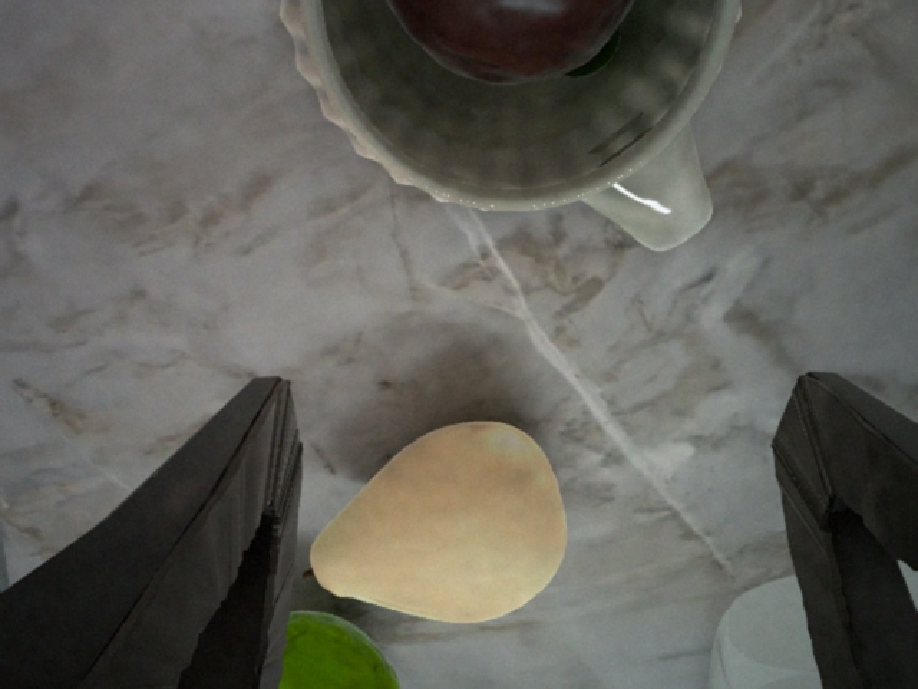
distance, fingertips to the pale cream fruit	152 millimeters.
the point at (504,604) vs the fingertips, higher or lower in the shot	Lower.
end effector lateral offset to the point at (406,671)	Left by 35 millimeters.
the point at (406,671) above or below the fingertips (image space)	Below.
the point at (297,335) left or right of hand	Left.
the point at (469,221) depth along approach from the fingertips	141 millimeters.
